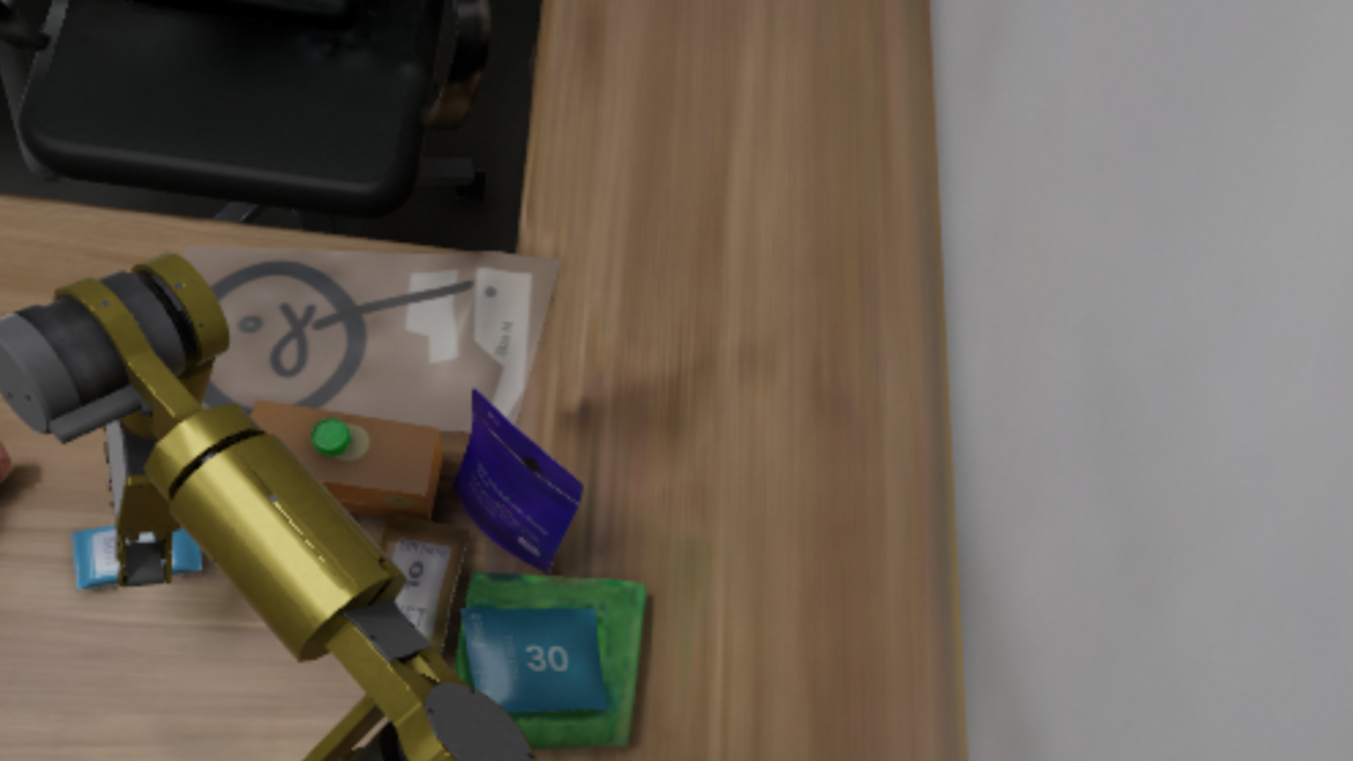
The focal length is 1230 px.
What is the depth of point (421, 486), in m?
1.023
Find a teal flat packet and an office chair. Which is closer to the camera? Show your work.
Teal flat packet: at (530, 647), depth ≈ 103.9 cm
Office chair: at (298, 115), depth ≈ 155.7 cm
Depths: 103.9 < 155.7
Closer: teal flat packet
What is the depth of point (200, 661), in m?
1.001
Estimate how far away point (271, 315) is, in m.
1.120
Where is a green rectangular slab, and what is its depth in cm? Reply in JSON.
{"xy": [568, 724], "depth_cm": 103.1}
